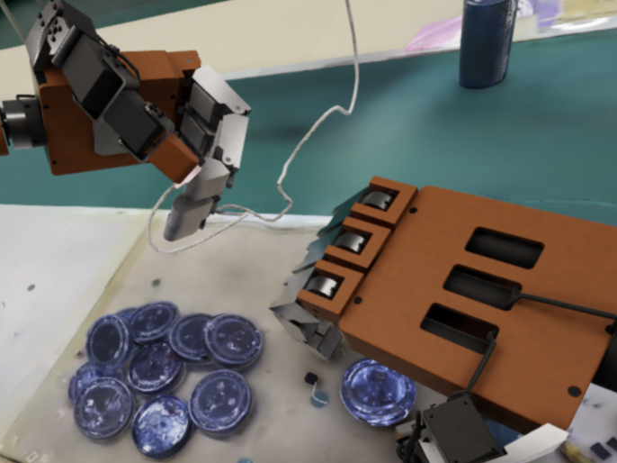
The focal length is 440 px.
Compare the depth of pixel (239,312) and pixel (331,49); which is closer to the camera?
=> Pixel (239,312), by the look of it.
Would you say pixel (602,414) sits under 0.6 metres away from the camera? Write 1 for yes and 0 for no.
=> 1
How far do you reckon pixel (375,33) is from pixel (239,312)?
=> Approximately 0.659 metres.
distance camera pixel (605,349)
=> I'd estimate 0.235 metres.
